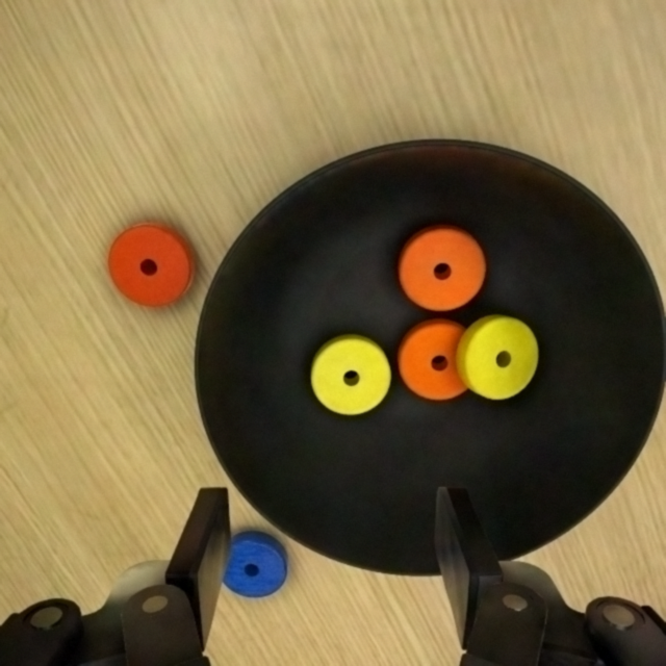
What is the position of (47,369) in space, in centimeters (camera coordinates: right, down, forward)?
(-14.2, 1.8, 30.0)

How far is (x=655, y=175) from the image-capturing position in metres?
0.257

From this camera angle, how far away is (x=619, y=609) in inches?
4.52

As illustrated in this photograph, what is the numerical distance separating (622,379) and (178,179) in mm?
204

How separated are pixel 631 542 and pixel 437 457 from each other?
4.71 inches

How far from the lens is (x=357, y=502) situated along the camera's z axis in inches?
10.86

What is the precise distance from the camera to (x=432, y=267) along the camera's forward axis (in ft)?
0.851

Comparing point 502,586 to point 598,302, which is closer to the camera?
point 502,586

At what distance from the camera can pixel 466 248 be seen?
0.838 ft

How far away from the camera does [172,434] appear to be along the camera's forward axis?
1.012 ft

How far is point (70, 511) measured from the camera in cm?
32.6

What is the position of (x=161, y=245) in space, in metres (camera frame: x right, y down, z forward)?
(-0.075, -0.039, 0.267)

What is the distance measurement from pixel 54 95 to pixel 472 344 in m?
0.208

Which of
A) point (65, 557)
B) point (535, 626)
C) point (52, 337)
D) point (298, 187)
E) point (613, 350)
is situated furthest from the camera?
point (65, 557)

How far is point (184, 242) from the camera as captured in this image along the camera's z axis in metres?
0.271

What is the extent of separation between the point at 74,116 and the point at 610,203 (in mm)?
234

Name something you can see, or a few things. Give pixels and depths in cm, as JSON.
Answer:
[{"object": "blue ring", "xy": [266, 566], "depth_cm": 32.0}, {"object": "red-orange ring", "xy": [126, 249], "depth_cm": 26.8}, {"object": "yellow ring", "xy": [367, 380], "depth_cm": 27.8}]

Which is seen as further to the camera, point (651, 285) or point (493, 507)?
point (493, 507)
